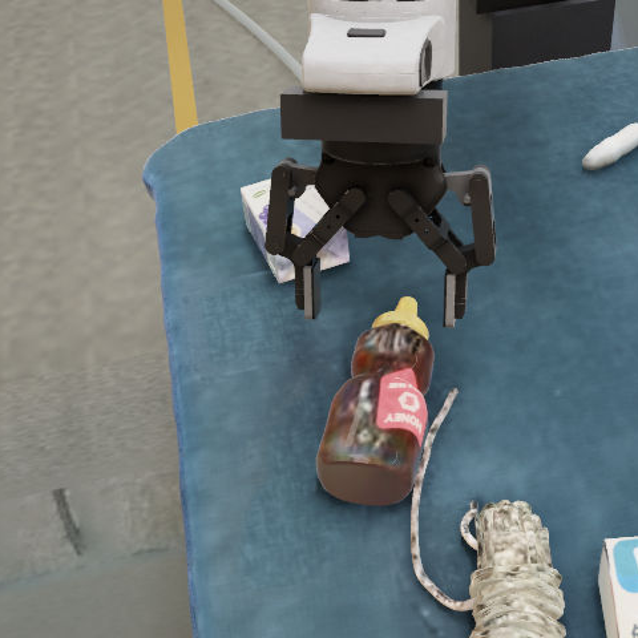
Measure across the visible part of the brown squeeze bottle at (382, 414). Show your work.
Real span ≈ 6.6 cm
Opposite edges: (332, 400), (427, 427)
Span in pixels = sqrt((427 - 332)^2 + (427 - 400)^2) = 99 px
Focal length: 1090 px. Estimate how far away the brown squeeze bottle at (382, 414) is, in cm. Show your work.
Depth = focal length * real span / span in pixels = 1090 * 6.6 / 99 = 72.7 cm
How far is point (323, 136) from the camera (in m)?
0.602
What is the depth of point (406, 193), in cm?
66.9
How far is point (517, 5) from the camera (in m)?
1.182
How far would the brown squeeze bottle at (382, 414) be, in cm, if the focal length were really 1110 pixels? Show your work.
Depth = focal length * real span / span in pixels = 1110 * 6.6 / 99 = 74.0 cm
